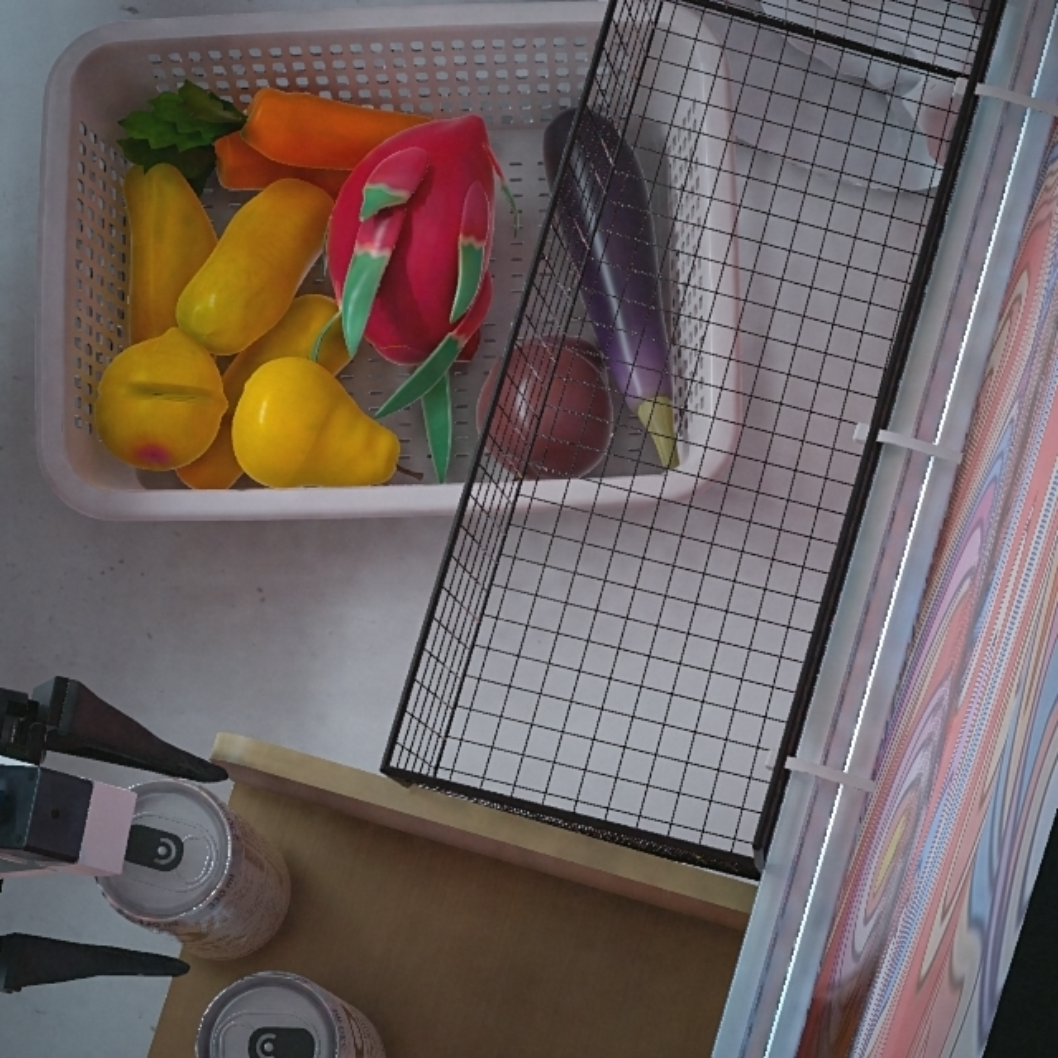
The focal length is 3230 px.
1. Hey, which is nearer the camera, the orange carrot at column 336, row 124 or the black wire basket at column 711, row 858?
The black wire basket.
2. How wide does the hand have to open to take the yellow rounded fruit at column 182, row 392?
0.07 meters.
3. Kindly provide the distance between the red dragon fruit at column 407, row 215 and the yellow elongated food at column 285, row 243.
0.08 meters.
